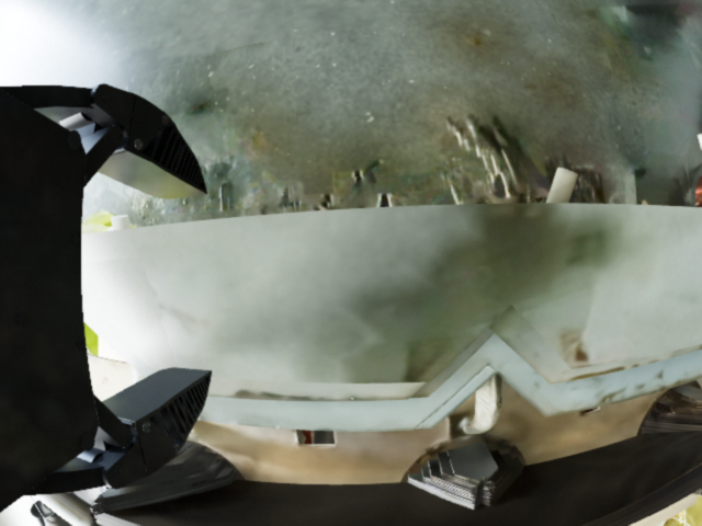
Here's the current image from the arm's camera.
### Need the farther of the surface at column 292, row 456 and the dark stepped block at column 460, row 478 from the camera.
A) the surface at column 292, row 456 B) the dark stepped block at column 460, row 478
A

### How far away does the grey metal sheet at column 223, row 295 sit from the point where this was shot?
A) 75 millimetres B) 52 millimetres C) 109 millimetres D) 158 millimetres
D

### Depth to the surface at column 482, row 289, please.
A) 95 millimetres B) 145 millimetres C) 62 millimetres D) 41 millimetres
B

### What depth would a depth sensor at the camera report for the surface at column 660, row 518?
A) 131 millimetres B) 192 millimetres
B

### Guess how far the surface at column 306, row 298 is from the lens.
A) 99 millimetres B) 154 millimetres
B

